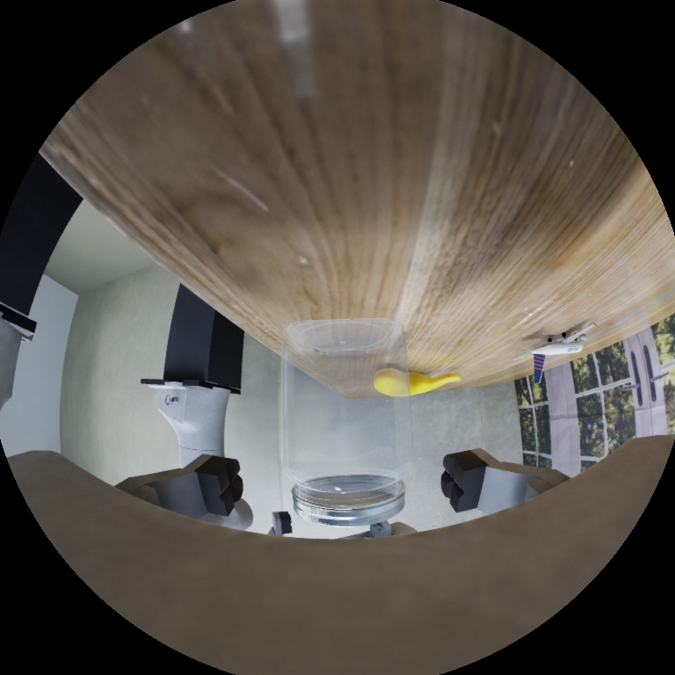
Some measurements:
Question: Checking: how far is the white toy airplane @ (541,352) from point (252,281)? Round it. Tell me briefly.
Answer: I'd say 28 cm.

Question: Checking: how far is the yellow banana @ (418,380) from point (292,561)? Round it. Tell me briefly.
Answer: I'd say 37 cm.

Question: Checking: how far is the clear jar @ (340,359) from point (267,456)? Round it. Tell me briefly.
Answer: I'd say 95 cm.

Question: Checking: how far is point (293,180) from point (386,589)? Round it. Tell me briefly.
Answer: I'd say 9 cm.

